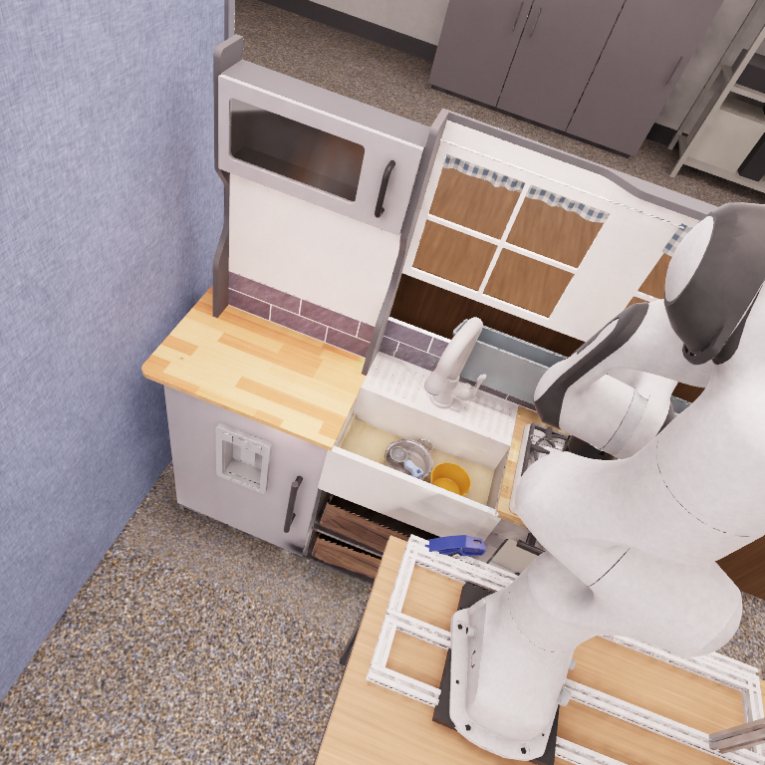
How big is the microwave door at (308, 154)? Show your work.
Physical size: about 32.3 cm
Edge pixels: (218, 121), (412, 192)
Size in pixels = sqrt((412 - 218)^2 + (192 - 121)^2) = 207 px
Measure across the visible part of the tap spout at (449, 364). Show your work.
Physical size: about 15.3 cm
Edge pixels: (432, 394), (479, 318)
Size in pixels = sqrt((479 - 432)^2 + (394 - 318)^2) = 89 px
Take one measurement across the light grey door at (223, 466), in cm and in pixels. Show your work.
Physical size: about 33.7 cm
Edge pixels: (171, 446), (315, 503)
Size in pixels = sqrt((315 - 171)^2 + (503 - 446)^2) = 155 px
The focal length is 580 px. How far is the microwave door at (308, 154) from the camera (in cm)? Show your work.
Depth = focal length * physical size / size in pixels = 580 * 32.3 / 207 = 90.5 cm
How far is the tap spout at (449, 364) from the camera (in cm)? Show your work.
Depth = focal length * physical size / size in pixels = 580 * 15.3 / 89 = 99.7 cm
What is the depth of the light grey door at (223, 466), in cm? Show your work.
Depth = focal length * physical size / size in pixels = 580 * 33.7 / 155 = 126.1 cm
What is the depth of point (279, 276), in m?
1.14
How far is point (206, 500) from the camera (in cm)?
138.6
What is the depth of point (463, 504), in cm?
106.4
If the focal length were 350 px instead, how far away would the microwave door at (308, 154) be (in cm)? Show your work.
Depth = focal length * physical size / size in pixels = 350 * 32.3 / 207 = 54.6 cm
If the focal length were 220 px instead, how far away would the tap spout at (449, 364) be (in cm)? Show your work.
Depth = focal length * physical size / size in pixels = 220 * 15.3 / 89 = 37.8 cm
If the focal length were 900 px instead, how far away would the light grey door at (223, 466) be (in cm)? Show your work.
Depth = focal length * physical size / size in pixels = 900 * 33.7 / 155 = 195.7 cm
